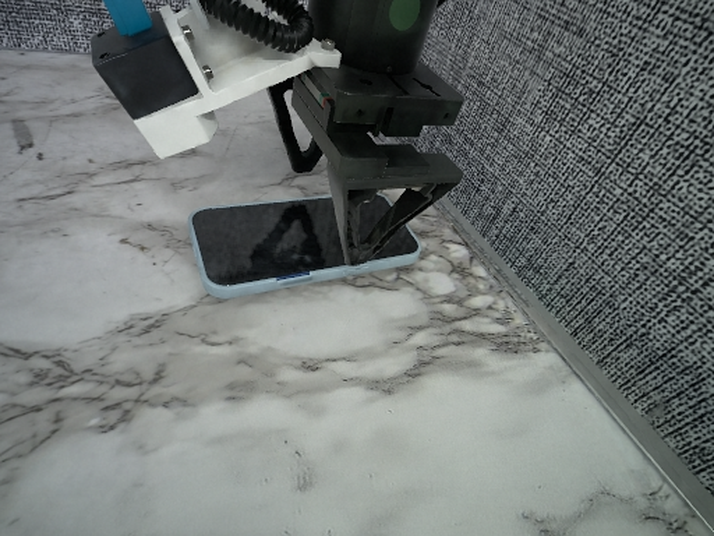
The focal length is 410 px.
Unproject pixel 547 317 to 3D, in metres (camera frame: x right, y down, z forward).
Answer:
(0.163, 0.042, 0.353)

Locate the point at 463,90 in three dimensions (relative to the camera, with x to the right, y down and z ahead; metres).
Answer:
(0.105, -0.175, 0.404)

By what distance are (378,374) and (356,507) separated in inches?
2.66

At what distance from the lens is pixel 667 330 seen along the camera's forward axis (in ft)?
0.922

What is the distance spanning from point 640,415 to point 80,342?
0.369m

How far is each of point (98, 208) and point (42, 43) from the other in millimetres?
285

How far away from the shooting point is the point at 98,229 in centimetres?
25.2

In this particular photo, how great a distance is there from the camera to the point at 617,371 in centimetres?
31.7

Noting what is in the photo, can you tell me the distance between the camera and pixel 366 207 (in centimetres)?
31.2

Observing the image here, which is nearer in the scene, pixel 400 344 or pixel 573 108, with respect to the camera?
pixel 400 344

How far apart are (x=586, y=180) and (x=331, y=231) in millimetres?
199

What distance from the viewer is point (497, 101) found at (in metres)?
0.372

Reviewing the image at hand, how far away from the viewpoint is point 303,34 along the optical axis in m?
0.166

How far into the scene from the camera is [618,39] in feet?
0.909

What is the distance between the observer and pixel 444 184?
204mm

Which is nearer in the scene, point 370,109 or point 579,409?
point 370,109

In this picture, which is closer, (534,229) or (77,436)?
(77,436)
